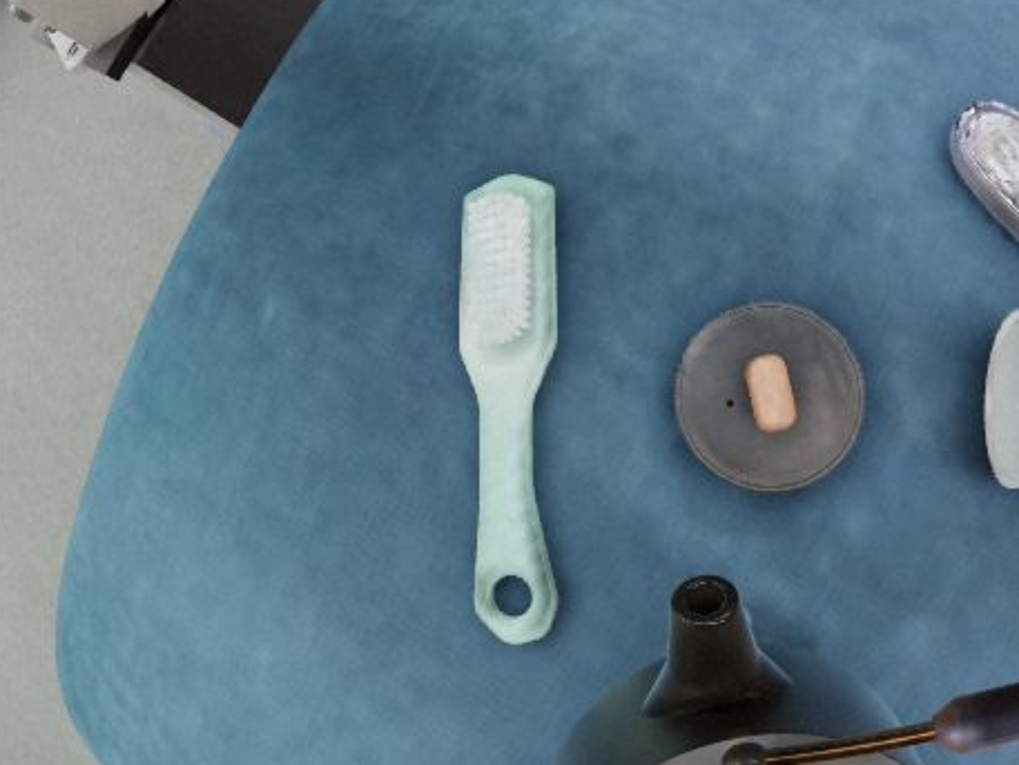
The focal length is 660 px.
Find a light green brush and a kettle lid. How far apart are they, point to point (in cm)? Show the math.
Light green brush: pixel (516, 331), depth ≈ 21.7 cm
Kettle lid: pixel (761, 424), depth ≈ 18.5 cm
Gap in the image plane ≈ 8.0 cm
Depth gap = 21.7 - 18.5 = 3.2 cm
Distance = √(gap in the image plane² + depth gap²) = √(8.0² + 3.2²) = 8.6 cm
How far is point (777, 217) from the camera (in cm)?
20.6
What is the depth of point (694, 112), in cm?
21.4
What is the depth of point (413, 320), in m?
0.24
